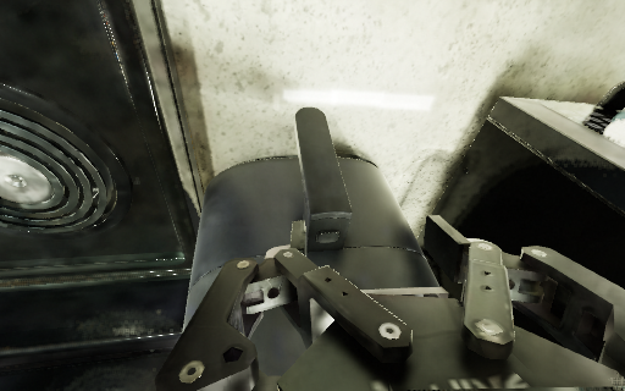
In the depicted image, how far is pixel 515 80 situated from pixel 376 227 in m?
0.27

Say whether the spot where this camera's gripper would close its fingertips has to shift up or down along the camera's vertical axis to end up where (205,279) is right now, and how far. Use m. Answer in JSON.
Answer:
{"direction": "down", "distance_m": 0.051}

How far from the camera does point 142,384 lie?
263 mm

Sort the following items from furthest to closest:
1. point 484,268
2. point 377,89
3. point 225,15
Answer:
point 377,89 > point 225,15 > point 484,268

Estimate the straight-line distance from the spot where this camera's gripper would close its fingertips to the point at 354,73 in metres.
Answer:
0.20

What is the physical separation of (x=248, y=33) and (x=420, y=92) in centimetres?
20.5

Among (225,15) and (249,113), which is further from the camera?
(249,113)

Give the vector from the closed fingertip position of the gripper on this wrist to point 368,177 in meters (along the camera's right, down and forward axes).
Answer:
(0.036, -0.042, 0.154)

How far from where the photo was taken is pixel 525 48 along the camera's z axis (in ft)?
1.00

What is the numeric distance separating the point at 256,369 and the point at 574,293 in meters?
0.11

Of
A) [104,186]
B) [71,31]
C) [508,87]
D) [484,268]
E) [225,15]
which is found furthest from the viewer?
[508,87]

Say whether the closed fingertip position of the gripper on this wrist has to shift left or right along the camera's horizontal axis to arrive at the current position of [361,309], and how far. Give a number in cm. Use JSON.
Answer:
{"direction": "left", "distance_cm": 1.8}

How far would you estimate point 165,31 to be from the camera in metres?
0.25

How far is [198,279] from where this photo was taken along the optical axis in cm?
23.4

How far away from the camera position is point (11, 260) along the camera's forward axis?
0.33 metres

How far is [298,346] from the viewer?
0.18m

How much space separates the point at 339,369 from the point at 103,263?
38.6 cm

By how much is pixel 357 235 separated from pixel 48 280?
39.2cm

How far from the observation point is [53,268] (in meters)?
0.33

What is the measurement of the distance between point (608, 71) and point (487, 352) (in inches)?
18.85

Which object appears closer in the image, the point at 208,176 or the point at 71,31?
the point at 71,31

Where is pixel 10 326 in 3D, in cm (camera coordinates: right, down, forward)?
(-34.5, 15.0, 30.4)

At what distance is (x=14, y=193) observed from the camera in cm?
25.5

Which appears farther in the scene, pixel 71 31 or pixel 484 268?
pixel 71 31

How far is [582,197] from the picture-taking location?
0.23 meters

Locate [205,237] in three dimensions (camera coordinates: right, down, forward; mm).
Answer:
(-106, 42, 263)

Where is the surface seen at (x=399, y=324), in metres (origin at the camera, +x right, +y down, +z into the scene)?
(0.023, 0.034, 0.070)
